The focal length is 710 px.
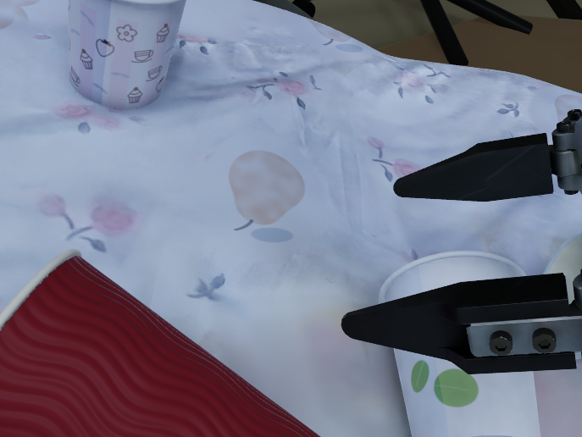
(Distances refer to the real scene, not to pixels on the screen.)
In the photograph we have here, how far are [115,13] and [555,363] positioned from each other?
279mm

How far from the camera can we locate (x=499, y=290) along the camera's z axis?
17.5 centimetres

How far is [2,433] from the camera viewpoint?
20.2 cm

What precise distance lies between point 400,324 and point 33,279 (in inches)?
4.37

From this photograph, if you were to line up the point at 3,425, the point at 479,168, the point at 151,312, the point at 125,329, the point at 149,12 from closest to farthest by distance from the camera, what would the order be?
the point at 3,425, the point at 125,329, the point at 151,312, the point at 479,168, the point at 149,12

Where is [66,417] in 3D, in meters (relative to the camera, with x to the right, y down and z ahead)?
(-0.065, 0.057, 0.205)

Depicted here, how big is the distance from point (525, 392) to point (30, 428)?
0.622ft

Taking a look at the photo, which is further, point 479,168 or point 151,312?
point 479,168

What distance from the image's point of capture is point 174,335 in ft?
0.786

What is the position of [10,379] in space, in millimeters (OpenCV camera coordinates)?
(-80, 46, 203)

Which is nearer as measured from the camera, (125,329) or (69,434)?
(69,434)

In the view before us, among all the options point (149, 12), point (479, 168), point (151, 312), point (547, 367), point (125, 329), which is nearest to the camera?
point (547, 367)

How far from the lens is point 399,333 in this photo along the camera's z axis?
189 mm

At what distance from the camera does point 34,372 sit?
0.205 m

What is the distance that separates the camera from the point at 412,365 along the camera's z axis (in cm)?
30.2

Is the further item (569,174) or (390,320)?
(569,174)

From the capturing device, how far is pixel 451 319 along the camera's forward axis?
0.579 feet

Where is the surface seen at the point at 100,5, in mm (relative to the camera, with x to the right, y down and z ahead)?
(-95, -107, 358)

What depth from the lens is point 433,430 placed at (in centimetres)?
28.2

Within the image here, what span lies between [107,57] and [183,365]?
20.9cm

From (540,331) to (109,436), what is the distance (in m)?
0.125

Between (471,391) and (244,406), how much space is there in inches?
3.93

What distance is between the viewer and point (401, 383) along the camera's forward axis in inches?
12.29
